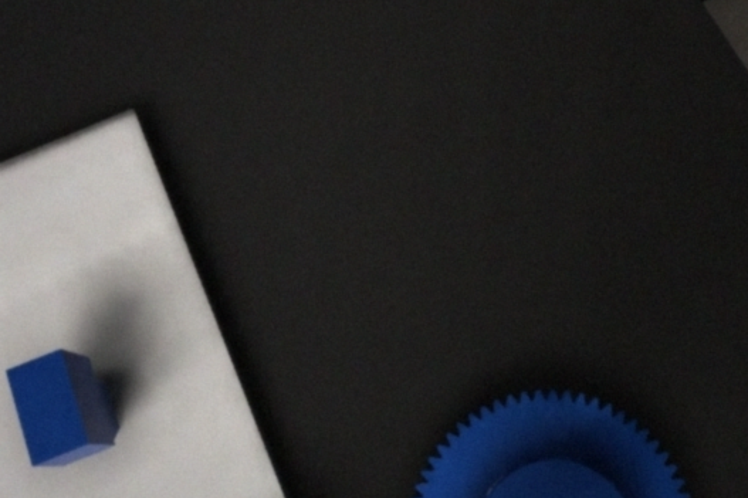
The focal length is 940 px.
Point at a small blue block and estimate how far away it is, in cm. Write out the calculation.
Position in the image: (68, 409)
Edges: (47, 353), (79, 459)
Span in pixels = sqrt((79 - 47)^2 + (459 - 353)^2) = 111 px
Real span: about 2.4 cm
Distance = focal length * real span / span in pixels = 940 * 2.4 / 111 = 20.3 cm
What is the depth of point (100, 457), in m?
0.211
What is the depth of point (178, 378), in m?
0.216
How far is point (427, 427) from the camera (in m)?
0.219
